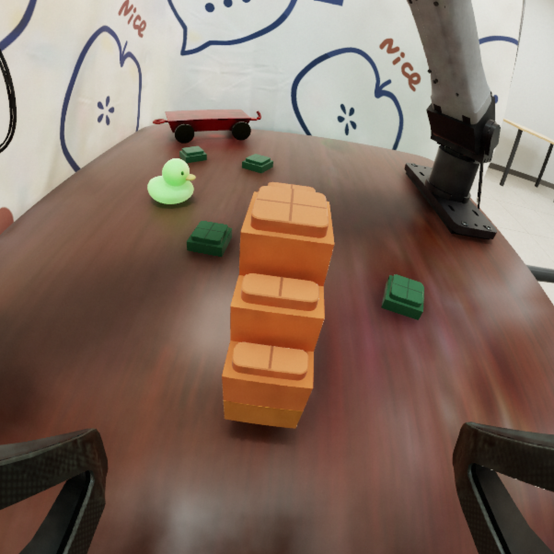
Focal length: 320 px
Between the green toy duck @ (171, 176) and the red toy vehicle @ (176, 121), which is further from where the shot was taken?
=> the red toy vehicle
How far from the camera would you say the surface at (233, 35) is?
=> 48.7 centimeters
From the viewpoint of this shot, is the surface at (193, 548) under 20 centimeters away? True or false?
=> true
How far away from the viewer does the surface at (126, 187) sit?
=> 34.0 centimeters
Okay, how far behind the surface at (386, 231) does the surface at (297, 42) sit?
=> 17.7 centimeters
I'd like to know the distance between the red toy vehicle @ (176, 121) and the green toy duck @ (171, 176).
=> 22.8 centimeters
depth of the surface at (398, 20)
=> 46.3 centimeters
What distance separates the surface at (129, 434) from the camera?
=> 13.9 centimeters
